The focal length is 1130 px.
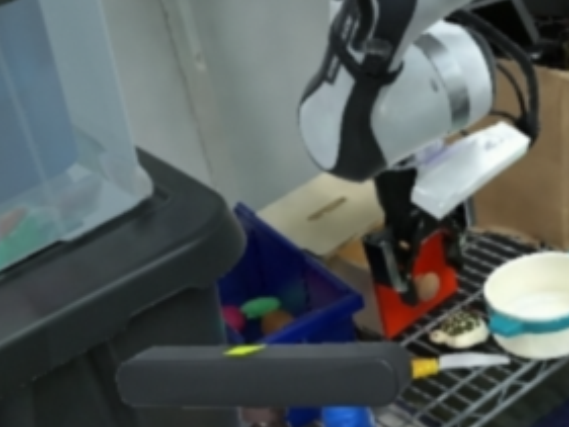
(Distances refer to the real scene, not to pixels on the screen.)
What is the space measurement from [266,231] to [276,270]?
0.152 ft

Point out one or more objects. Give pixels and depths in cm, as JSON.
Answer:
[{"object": "white round container", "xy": [527, 296], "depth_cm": 127.0}, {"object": "white toy", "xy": [456, 334], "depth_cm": 121.7}]

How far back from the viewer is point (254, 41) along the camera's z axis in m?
2.176

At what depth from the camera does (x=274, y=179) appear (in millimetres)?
2294

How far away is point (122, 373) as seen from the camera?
65.6cm

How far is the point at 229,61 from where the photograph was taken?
2.152 metres

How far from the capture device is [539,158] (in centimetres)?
133.7

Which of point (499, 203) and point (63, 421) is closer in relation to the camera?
point (63, 421)

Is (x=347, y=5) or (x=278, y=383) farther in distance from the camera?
(x=347, y=5)

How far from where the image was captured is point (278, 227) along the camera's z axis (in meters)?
1.331

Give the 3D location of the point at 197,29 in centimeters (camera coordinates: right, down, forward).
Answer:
(-15.8, -33.5, 208.8)

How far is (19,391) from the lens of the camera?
38.02 inches

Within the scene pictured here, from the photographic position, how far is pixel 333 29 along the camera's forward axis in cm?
89.9

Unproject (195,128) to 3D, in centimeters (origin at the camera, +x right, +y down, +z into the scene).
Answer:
(-16.7, -15.9, 214.0)

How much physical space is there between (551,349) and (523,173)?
27.5cm

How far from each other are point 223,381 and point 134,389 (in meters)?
0.058

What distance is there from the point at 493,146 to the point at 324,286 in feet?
0.758

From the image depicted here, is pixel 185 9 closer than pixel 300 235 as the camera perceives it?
No
